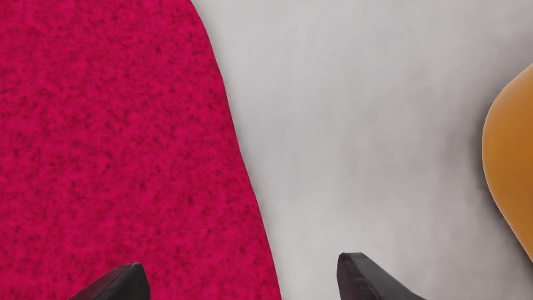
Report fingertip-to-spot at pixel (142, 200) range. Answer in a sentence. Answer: The Euclidean distance from the gripper fingertips to the spot at pixel (142, 200) is 7.2 inches.
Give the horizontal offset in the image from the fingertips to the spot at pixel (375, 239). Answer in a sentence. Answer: The left-right offset of the spot at pixel (375, 239) with respect to the end effector is 3.0 inches right.
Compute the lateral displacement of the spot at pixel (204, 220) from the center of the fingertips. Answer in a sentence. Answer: Centering the tool tip on the spot at pixel (204, 220) calls for a sideways translation of 1.0 inches left.
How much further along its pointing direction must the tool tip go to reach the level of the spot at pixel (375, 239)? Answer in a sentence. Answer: The approach-axis offset between the TCP and the spot at pixel (375, 239) is 5.1 inches.
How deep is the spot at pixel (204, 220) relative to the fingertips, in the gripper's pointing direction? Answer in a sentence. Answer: Along the gripper's pointing direction, the spot at pixel (204, 220) lies ahead of the fingertips by 4.6 inches.
